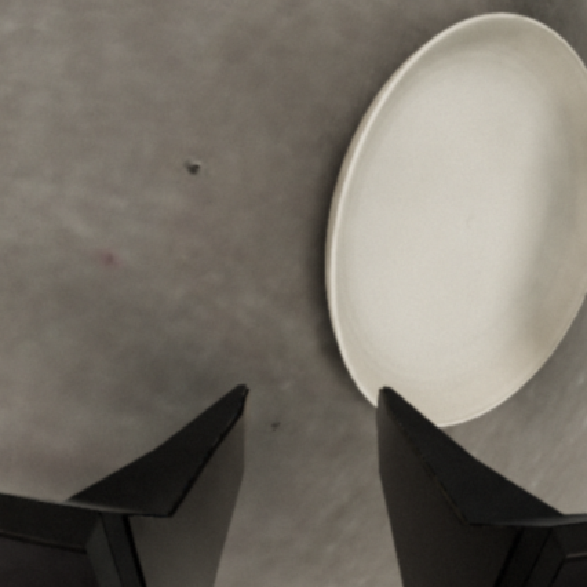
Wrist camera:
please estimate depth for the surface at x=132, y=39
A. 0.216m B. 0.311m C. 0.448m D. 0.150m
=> D.
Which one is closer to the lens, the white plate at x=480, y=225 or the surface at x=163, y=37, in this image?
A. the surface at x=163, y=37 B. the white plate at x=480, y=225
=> A.
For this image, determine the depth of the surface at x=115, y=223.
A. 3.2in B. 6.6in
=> B.
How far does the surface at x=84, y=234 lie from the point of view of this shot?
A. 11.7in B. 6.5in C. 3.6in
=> B.
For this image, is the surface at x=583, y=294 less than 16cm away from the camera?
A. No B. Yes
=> A.
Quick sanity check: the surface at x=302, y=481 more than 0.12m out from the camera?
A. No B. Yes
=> B.
